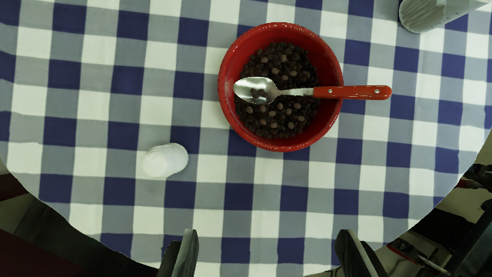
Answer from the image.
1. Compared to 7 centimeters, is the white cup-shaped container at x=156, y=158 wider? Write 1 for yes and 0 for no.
0
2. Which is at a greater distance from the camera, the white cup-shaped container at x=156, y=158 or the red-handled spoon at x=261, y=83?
red-handled spoon
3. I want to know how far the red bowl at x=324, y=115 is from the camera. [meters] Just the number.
0.253
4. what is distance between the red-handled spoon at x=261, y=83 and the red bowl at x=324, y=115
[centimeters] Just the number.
9.9
